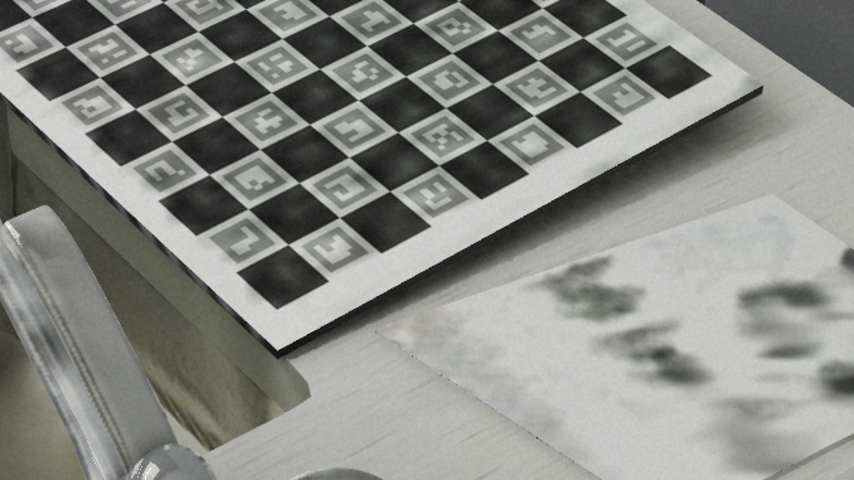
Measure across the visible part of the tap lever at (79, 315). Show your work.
Real span ≈ 10.0 cm
Edges: (24, 213), (151, 450)
Span in the image = sqrt((151 - 24)^2 + (450 - 213)^2) = 269 px
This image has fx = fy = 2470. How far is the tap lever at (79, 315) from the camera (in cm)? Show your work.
Depth = focal length * real span / span in the image = 2470 * 10.0 / 269 = 91.8 cm
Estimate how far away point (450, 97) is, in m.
1.20
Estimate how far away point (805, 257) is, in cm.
114.2
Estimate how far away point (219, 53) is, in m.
1.22
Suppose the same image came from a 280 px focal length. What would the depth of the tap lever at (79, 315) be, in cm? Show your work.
Depth = focal length * real span / span in the image = 280 * 10.0 / 269 = 10.4 cm
